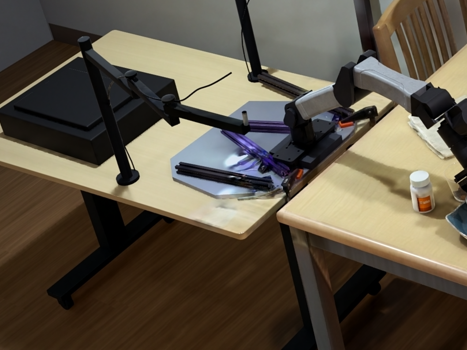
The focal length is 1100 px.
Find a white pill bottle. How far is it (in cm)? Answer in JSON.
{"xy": [425, 199], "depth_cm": 253.2}
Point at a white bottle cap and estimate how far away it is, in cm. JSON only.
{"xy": [422, 178], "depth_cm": 251.7}
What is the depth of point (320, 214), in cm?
263.3
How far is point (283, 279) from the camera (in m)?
3.672
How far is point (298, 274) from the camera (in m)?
3.176
